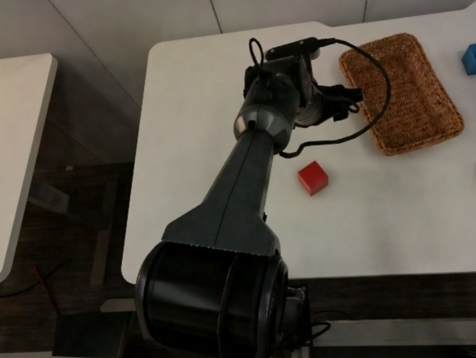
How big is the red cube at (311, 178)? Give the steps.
True size: about 5.8 cm
Edge pixels: (303, 186), (323, 170)
Size in pixels = sqrt((323 - 303)^2 + (186 - 170)^2) = 26 px
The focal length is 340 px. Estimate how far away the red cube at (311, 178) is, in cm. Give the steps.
Depth = focal length * true size / size in pixels = 340 * 5.8 / 26 = 75.8 cm
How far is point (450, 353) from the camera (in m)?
0.588
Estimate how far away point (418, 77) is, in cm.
80.7
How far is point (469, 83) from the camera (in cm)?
81.8
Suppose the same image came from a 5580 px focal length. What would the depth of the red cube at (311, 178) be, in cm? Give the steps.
Depth = focal length * true size / size in pixels = 5580 * 5.8 / 26 = 1244.8 cm
